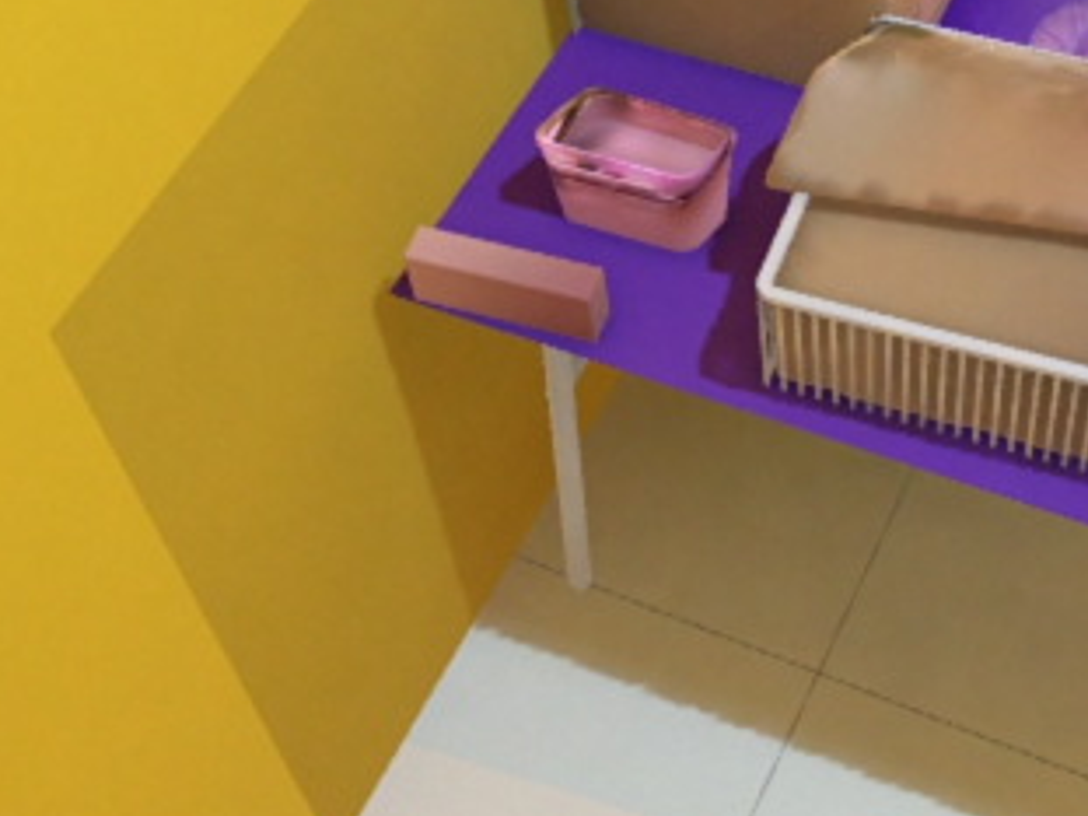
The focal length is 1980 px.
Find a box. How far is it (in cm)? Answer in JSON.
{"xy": [456, 264], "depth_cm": 162.5}
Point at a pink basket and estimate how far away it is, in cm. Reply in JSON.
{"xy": [599, 176], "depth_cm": 164.4}
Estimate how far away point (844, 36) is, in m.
1.699
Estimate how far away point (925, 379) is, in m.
1.511
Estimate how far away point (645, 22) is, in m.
1.806
